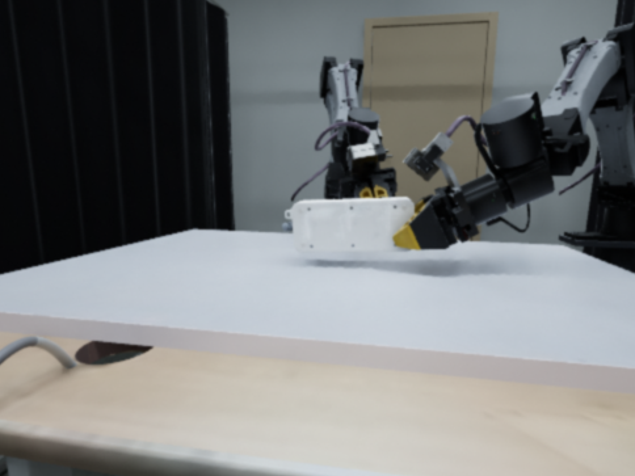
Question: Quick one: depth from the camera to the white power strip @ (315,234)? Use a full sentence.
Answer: In camera coordinates, the white power strip @ (315,234) has a depth of 47.9cm.

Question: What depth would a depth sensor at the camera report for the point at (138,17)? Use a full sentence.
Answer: The point at (138,17) lies at roughly 171.9cm from the camera.

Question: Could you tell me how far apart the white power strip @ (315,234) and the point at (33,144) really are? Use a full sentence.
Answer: Measured point to point, the white power strip @ (315,234) and the point at (33,144) are 133.5cm apart.

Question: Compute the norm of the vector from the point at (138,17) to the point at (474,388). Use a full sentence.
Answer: The point at (474,388) lies at a distance from the point at (138,17) of about 210.9cm.

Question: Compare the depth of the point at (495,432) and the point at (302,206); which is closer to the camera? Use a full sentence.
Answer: Of the point at (495,432) and the point at (302,206), the camera is closer to the point at (495,432).

